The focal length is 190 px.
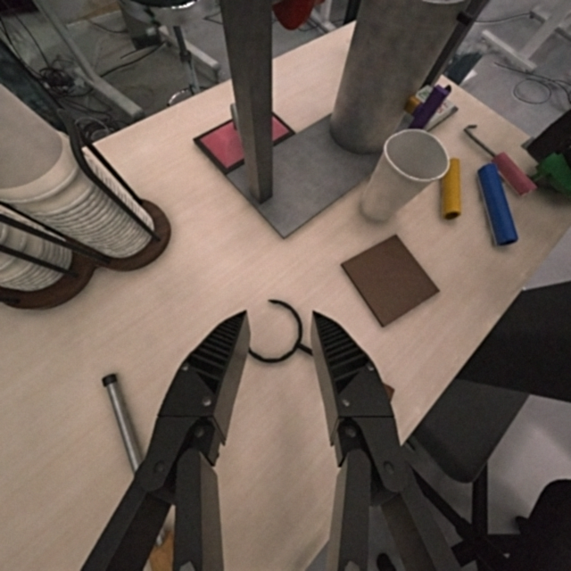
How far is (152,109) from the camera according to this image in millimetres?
1154

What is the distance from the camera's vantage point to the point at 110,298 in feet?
0.804

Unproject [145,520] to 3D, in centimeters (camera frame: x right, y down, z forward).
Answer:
(-4.4, 7.3, 6.1)

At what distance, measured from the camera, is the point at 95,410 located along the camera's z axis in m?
0.212

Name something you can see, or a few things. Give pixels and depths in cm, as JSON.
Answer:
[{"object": "tile", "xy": [380, 275], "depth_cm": 26.9}, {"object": "double cup holder", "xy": [95, 258], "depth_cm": 22.7}, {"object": "blue pipe", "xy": [501, 207], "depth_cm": 29.6}, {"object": "rig", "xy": [299, 169], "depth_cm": 31.1}, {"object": "rod", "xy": [128, 439], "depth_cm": 19.7}, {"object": "hook", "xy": [521, 186], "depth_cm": 32.2}]

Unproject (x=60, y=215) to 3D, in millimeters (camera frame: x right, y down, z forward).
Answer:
(-195, -61, 169)

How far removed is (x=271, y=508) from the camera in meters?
0.198

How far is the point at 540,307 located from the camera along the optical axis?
1.097ft

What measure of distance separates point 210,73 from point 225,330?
73.93 inches

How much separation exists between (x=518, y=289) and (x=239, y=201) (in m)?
0.430

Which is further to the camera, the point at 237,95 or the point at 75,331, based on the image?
the point at 75,331

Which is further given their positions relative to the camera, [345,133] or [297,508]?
[345,133]

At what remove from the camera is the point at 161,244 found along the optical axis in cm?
25.7

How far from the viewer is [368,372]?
9.0 cm

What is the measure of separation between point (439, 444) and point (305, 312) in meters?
0.650

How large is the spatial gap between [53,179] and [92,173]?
0.081ft

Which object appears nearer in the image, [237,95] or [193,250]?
[237,95]

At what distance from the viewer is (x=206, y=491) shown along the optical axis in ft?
0.207
